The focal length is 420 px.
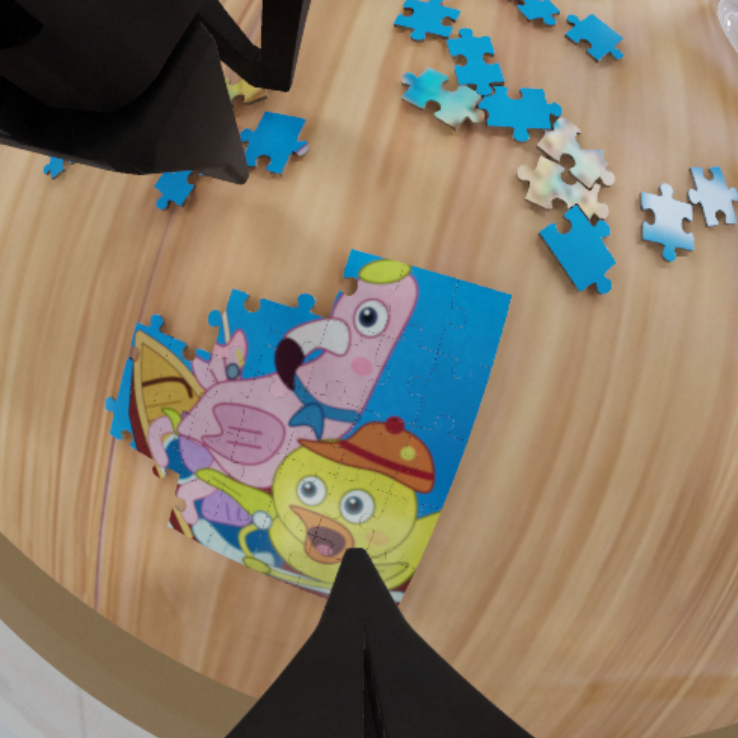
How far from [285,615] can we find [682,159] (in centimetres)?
19.6

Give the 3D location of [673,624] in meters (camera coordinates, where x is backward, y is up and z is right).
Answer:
(-0.104, -0.097, 0.109)

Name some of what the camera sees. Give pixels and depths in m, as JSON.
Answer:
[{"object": "partly built cartoon jigsaw puzzle", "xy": [252, 464], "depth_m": 0.116}]

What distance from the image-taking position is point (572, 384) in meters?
0.107

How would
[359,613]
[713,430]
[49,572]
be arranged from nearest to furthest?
[359,613] → [713,430] → [49,572]

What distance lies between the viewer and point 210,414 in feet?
0.383

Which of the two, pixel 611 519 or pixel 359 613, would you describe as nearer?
pixel 359 613

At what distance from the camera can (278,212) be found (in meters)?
0.115

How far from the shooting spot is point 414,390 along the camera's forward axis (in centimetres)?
11.0

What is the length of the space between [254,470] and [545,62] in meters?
0.159

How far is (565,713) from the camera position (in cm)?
10.9

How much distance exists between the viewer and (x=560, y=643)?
0.358 feet

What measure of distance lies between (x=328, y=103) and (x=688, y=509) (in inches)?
6.90

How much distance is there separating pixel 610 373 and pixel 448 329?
0.162 feet

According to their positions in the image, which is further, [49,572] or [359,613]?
[49,572]

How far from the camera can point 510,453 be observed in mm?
110

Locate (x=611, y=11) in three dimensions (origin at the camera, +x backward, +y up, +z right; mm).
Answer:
(-97, 129, 98)

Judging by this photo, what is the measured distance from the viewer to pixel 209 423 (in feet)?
0.384
